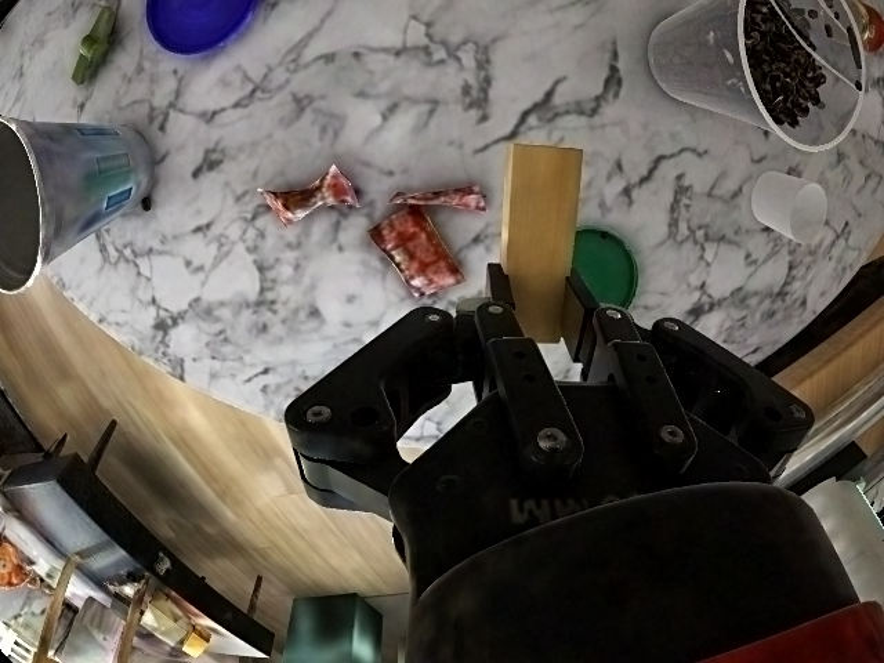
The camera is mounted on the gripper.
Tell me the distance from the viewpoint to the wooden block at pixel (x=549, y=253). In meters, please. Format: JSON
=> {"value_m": 0.151}
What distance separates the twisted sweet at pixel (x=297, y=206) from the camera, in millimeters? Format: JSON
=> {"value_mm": 246}
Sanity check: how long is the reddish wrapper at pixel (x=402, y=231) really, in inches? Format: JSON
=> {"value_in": 2.4}
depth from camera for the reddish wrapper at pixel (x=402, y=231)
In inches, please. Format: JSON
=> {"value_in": 10.6}
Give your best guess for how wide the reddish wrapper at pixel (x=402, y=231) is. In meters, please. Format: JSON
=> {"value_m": 0.035}
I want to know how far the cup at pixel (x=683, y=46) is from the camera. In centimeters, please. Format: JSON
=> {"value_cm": 17.0}
